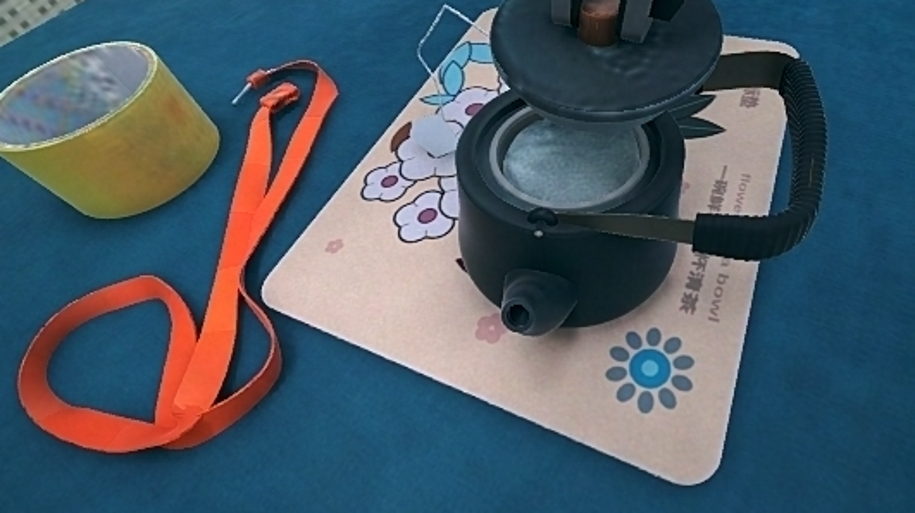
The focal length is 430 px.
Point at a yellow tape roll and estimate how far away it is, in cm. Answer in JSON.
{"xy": [81, 147], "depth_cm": 21.0}
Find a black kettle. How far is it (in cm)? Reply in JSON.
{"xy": [598, 260], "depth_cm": 14.3}
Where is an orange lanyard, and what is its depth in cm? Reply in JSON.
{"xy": [178, 401], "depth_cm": 17.1}
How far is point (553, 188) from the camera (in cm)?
16.1
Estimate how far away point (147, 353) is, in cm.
19.8
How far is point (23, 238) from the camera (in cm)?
24.7
